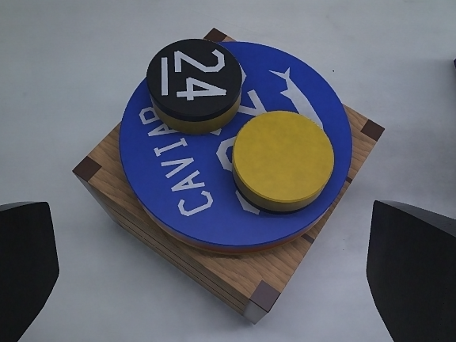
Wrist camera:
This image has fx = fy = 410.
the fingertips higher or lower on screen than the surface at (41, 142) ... lower
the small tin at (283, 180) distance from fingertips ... 0.097 m
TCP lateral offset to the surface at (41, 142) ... 0.168 m to the left
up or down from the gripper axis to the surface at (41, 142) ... down
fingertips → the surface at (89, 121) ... 0.291 m
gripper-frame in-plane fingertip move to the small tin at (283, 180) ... 0.024 m to the right, 0.013 m down
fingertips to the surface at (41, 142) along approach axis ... 0.243 m
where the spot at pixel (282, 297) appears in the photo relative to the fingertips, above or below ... below
